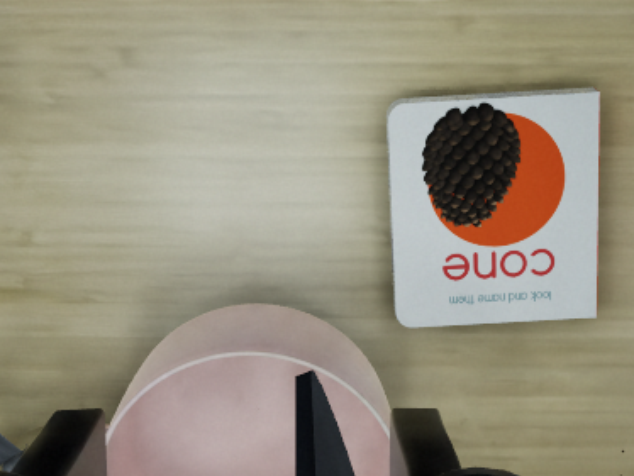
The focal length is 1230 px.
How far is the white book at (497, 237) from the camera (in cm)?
54.0
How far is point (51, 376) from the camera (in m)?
0.569
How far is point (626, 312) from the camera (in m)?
0.559
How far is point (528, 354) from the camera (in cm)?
56.6
